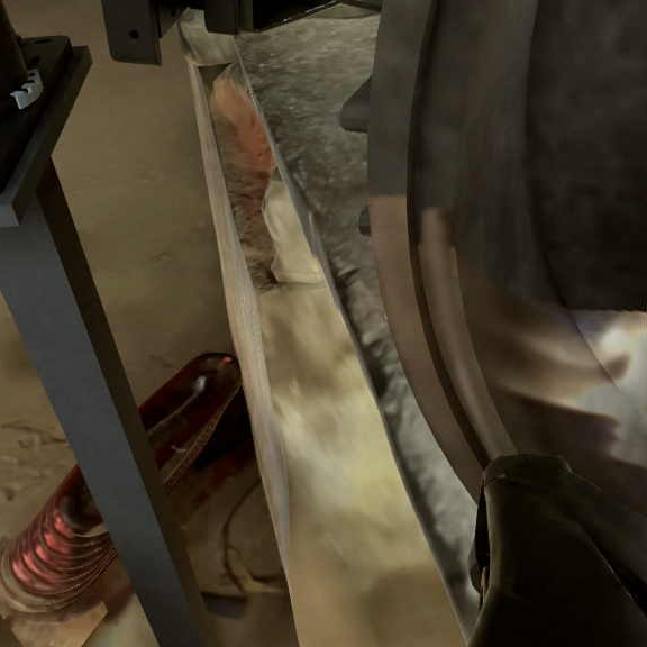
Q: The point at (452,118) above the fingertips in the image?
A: yes
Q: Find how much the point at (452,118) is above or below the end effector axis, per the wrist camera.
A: 1.5 inches up
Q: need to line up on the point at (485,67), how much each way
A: 0.1 inches left, 1.7 inches up
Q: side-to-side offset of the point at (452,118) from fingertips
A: 0.3 inches left
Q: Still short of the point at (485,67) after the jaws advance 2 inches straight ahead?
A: no
